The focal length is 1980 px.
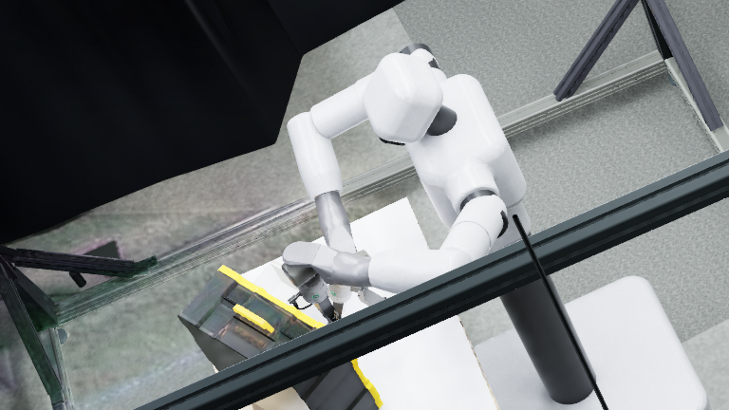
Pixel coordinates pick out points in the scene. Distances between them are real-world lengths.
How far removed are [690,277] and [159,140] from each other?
68.95 inches

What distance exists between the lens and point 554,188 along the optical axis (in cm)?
571.1

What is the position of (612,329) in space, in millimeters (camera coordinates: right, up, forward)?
(628, -316, 5018)

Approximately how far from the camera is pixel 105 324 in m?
5.987

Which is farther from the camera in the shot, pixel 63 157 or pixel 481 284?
pixel 63 157

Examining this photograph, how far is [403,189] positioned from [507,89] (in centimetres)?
44.9

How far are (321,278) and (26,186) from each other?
237.9 cm

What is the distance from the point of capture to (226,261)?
19.600 ft

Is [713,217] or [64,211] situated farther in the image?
[64,211]

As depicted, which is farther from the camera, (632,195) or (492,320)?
(492,320)

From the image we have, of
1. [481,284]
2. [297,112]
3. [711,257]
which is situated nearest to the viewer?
[481,284]

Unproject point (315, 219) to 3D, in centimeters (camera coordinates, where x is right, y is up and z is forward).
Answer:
(-14.7, -4.4, 595.3)

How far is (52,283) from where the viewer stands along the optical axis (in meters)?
6.167

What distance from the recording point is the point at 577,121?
5837 millimetres

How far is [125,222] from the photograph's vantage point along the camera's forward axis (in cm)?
621.9

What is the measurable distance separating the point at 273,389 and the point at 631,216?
61.9 cm

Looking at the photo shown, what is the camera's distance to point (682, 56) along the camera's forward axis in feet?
17.945

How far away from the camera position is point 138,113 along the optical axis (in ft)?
19.906

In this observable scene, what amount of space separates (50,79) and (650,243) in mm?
1848

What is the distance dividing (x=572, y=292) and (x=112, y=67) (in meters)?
1.554

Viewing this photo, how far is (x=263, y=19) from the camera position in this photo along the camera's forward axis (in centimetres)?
618.0

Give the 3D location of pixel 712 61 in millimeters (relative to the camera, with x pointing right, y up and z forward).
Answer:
(1017, 420, 5799)

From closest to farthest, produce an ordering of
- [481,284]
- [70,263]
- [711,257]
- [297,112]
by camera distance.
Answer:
1. [481,284]
2. [711,257]
3. [70,263]
4. [297,112]
